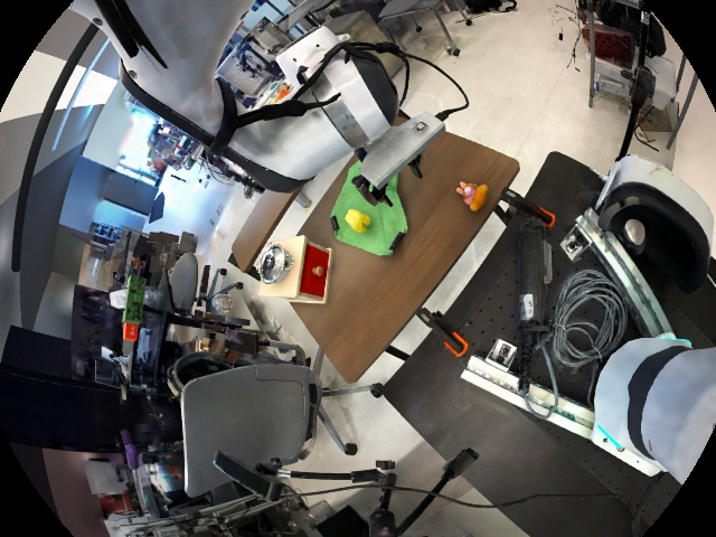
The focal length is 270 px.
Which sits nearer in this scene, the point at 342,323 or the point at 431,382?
the point at 431,382

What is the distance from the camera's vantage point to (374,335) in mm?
579

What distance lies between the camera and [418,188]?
0.605 metres

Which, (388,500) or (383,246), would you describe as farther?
(383,246)

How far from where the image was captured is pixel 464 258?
1205mm

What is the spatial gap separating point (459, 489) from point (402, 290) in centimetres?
111.0

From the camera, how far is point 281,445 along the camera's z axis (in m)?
0.838

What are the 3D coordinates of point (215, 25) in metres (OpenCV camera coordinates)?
(-0.067, -0.115, 0.077)

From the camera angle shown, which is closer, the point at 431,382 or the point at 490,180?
the point at 431,382

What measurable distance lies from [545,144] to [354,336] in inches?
53.01

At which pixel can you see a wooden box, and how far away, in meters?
[285, 289], 0.613 meters

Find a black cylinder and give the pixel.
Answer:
(534,291)

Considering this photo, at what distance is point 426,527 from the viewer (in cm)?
89.3

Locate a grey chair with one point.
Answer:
(258, 417)

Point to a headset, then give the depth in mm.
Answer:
[644,212], 223 mm

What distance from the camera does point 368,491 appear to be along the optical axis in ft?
3.701

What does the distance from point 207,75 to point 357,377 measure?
0.593 meters

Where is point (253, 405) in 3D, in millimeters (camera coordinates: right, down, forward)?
(-344, 451, 762)

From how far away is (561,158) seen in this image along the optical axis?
1.277ft

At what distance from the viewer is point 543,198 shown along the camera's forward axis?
0.402 metres

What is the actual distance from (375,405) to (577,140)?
1755mm
